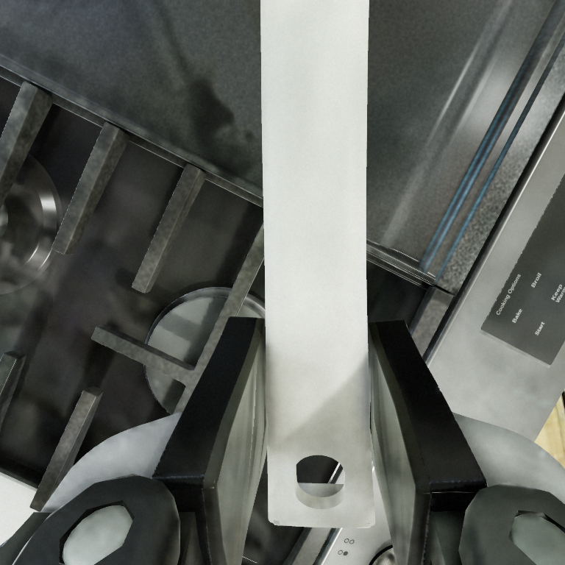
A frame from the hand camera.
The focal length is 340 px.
- fingertips → the black stovetop grate seen at 76,221: 22.4 centimetres
